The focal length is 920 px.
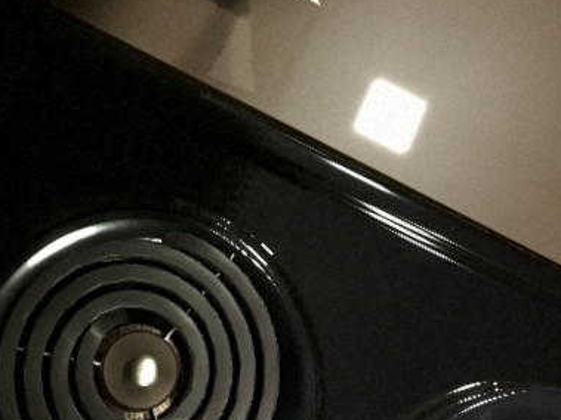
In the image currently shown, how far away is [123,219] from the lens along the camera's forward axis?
48.3cm

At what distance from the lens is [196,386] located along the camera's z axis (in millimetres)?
462

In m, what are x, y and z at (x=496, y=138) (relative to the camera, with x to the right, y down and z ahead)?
(0.128, -0.044, 0.572)

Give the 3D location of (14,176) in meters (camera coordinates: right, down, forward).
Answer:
(-0.141, -0.018, 0.475)

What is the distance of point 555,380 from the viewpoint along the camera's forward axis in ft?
1.775

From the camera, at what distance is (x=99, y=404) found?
44.5 cm

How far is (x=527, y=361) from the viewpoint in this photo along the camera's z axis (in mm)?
539

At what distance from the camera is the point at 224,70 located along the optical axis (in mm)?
528

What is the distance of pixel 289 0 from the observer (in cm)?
55.4

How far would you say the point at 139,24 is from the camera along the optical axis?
0.519m

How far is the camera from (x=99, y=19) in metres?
0.512
